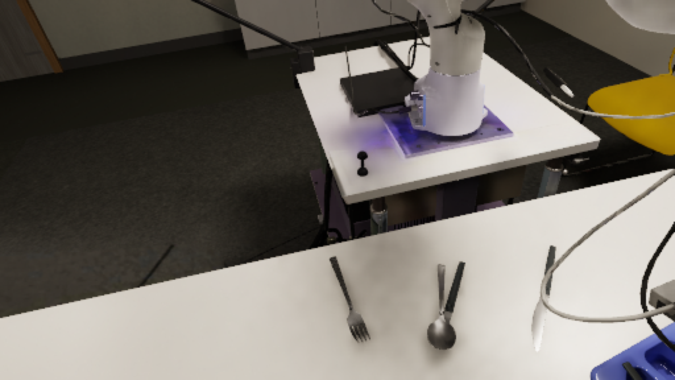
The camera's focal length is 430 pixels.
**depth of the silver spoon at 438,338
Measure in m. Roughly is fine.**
0.64m

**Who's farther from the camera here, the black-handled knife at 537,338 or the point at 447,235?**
The point at 447,235

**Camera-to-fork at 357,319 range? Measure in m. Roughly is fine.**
0.69m

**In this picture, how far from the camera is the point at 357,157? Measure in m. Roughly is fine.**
1.00m

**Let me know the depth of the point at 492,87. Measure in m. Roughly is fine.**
1.21m

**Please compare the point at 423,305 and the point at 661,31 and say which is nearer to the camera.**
The point at 661,31

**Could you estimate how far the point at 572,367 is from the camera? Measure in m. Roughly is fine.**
0.60m

